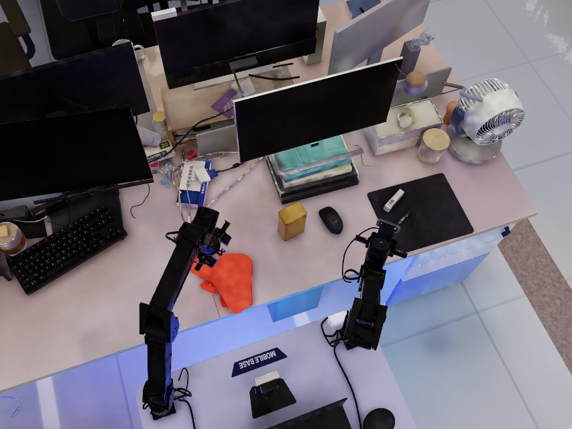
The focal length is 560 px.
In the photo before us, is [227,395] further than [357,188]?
No

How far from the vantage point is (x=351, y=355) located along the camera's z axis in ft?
5.698

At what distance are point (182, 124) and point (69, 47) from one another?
3.371 ft

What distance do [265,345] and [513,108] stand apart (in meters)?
1.115

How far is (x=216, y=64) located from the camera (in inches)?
74.16

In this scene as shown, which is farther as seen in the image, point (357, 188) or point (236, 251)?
point (357, 188)

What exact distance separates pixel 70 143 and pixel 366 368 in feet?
3.535

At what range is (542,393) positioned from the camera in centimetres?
244.2

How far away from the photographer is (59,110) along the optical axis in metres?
1.734

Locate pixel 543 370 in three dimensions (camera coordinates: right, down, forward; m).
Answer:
(1.139, 0.689, 2.489)

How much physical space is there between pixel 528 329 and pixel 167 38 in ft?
6.581

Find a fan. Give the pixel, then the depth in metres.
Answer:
(485, 141), 1.955 metres

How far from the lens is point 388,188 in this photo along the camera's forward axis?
2.010m

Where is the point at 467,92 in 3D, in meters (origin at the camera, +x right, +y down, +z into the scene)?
(0.637, -0.426, 1.970)

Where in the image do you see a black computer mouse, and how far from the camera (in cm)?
(334, 218), 190.8 cm

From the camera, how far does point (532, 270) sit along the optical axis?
8.878 feet

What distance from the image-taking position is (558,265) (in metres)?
2.725

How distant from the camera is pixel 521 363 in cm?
249.9

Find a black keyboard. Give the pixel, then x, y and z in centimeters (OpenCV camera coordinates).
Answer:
(33, 261), at (-80.6, 15.1, 178.3)

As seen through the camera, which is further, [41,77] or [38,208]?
[38,208]
